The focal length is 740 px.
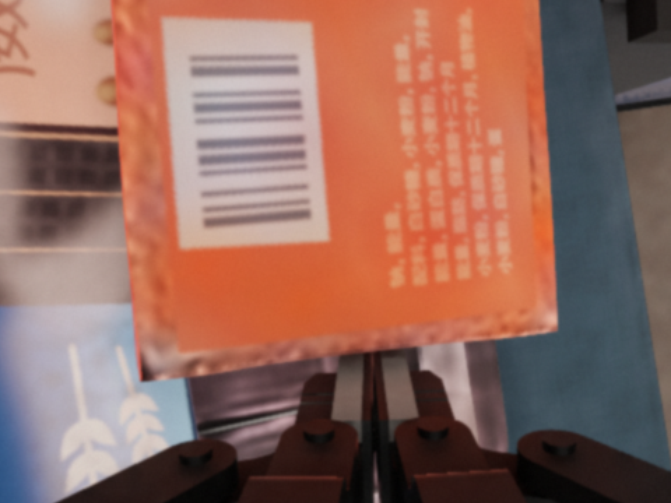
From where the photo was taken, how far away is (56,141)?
7.18 inches

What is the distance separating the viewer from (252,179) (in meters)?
0.14

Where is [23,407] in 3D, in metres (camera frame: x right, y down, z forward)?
(-0.075, 0.038, 0.181)

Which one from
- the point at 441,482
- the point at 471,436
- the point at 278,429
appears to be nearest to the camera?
the point at 441,482

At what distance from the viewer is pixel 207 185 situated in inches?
5.31

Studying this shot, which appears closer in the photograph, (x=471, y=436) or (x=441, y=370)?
(x=471, y=436)

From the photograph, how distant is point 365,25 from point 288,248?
0.149 ft

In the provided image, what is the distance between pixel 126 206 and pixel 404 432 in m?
0.06

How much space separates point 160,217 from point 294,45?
41 millimetres

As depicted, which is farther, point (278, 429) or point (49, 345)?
point (278, 429)

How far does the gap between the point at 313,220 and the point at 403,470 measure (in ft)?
0.18

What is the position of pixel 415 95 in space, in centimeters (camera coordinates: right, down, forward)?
(1.6, -3.1, 14.6)

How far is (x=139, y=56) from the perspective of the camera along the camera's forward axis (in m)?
0.13

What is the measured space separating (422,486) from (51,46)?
5.70 inches

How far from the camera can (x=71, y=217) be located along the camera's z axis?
0.18 meters

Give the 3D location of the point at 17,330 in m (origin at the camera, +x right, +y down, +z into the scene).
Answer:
(-0.076, 0.019, 0.181)

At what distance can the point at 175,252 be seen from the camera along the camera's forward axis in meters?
0.13

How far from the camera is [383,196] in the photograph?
0.14m

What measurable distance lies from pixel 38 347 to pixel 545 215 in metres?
0.12

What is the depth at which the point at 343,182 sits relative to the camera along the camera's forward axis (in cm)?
14.2

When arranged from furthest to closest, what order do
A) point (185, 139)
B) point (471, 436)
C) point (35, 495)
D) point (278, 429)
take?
point (278, 429)
point (35, 495)
point (185, 139)
point (471, 436)

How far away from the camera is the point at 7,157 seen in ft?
0.59

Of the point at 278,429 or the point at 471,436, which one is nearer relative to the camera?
the point at 471,436
